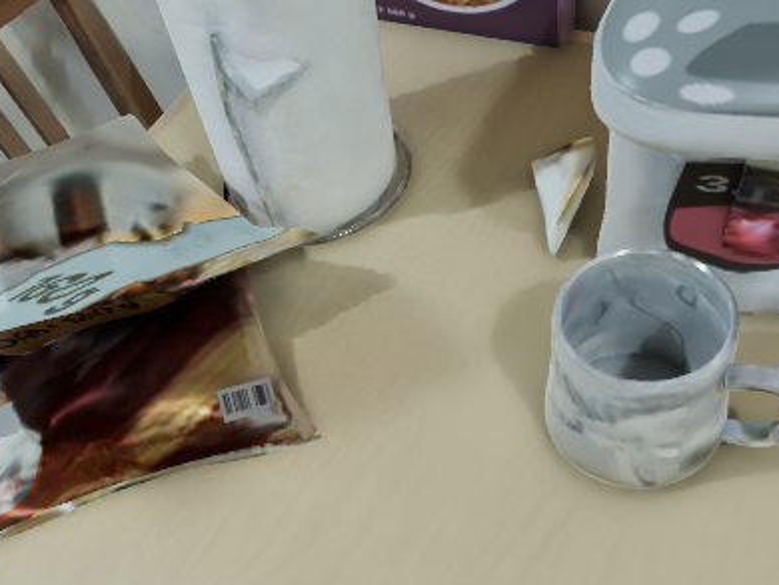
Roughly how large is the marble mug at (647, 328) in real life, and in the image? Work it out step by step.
Real size ≈ 13.4 cm
Endpoints: (618, 249), (698, 468)
Size in the image = √((698 − 618)² + (468 − 249)²) = 233 px
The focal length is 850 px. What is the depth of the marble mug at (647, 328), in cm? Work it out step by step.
Depth = focal length × real size / size in the image = 850 × 13.4 / 233 = 48.9 cm
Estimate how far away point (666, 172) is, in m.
0.490
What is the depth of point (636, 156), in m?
0.495
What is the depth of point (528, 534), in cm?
49.9
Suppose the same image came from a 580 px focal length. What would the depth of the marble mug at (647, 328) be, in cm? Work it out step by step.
Depth = focal length × real size / size in the image = 580 × 13.4 / 233 = 33.4 cm
